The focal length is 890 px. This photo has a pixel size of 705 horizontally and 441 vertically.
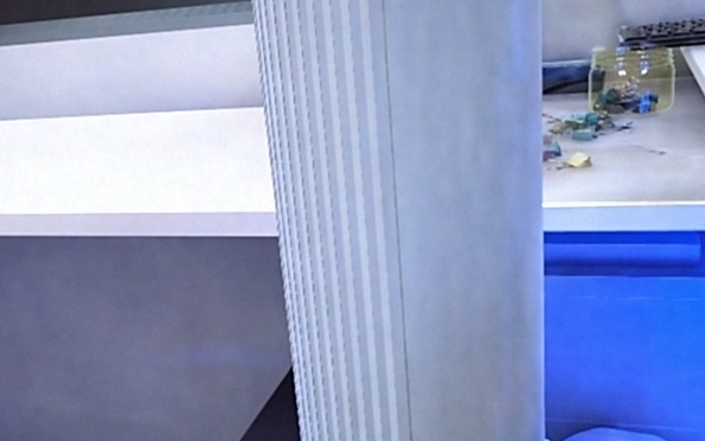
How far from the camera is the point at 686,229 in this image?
0.75 m

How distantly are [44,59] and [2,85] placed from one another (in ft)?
0.34

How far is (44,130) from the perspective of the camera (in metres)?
1.42

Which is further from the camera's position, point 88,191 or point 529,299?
point 88,191

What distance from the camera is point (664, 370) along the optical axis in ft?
3.16

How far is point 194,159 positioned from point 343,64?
676mm

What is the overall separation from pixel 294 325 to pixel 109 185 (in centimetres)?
53.6

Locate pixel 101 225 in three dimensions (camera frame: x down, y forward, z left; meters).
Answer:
(0.005, 0.879, 0.252)

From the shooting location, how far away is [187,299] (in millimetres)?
1588

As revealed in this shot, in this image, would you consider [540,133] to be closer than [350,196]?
No

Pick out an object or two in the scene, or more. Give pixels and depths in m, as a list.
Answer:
- clear jar (626, 84): 1.057 m

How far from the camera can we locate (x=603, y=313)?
0.96m

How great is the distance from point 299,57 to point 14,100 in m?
1.26

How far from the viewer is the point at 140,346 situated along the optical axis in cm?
164.5

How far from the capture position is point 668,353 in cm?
95.7

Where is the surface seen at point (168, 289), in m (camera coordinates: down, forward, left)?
(0.125, 1.592, 0.333)

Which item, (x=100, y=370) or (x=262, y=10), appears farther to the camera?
(x=100, y=370)

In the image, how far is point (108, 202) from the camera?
2.991ft
